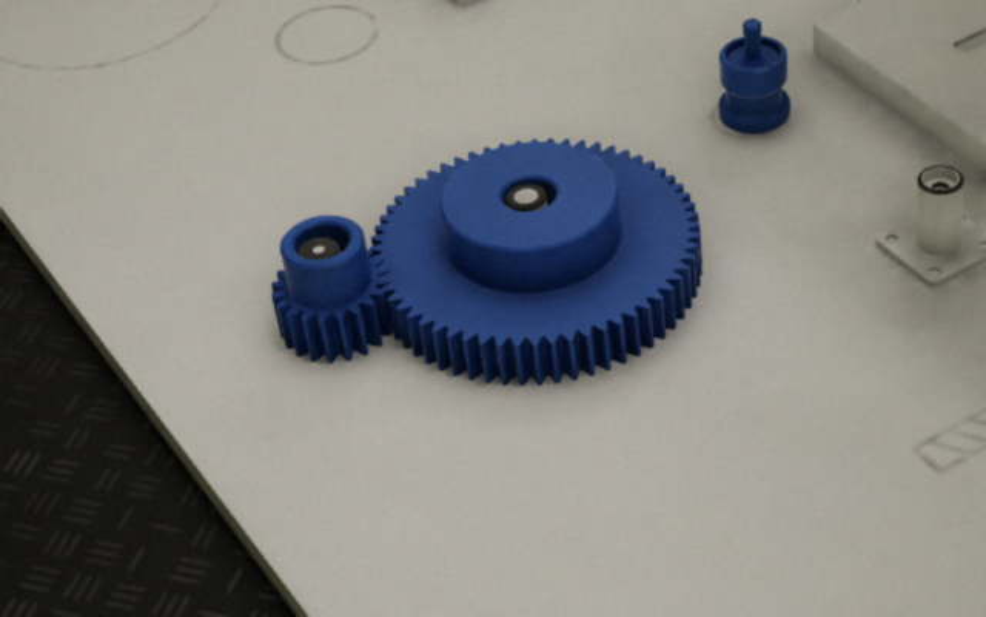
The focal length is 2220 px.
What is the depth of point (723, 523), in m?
0.37
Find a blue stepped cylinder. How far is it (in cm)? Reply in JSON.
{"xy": [746, 108], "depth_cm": 45.0}
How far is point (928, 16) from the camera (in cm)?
46.2
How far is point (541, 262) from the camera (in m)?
0.40
